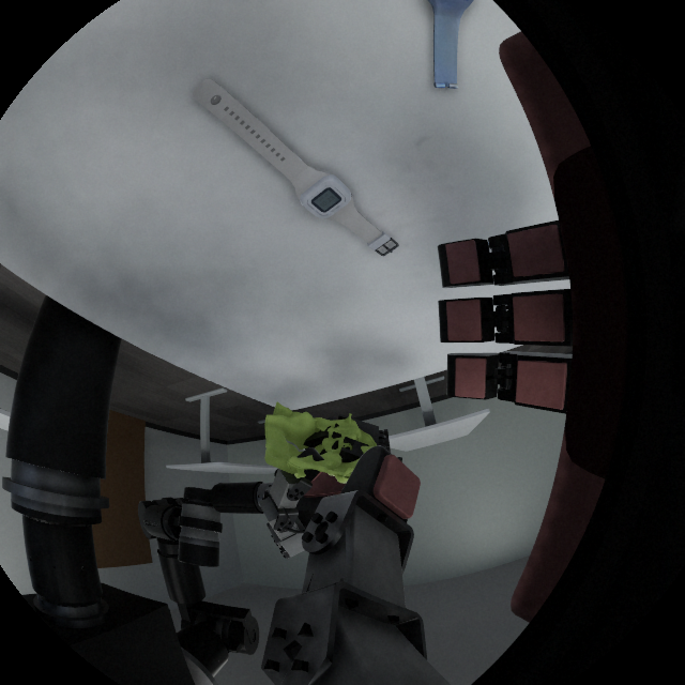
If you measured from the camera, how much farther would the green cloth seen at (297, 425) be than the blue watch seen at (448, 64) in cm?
approx. 21.6 cm
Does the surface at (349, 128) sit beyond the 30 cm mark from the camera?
no
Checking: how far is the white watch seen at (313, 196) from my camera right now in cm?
approx. 19.6 cm
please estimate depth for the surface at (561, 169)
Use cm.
approx. 1.4 cm
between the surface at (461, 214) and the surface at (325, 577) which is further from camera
the surface at (461, 214)
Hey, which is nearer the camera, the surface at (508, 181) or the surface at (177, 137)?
the surface at (177, 137)
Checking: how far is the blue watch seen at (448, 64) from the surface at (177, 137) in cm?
approx. 19.0 cm
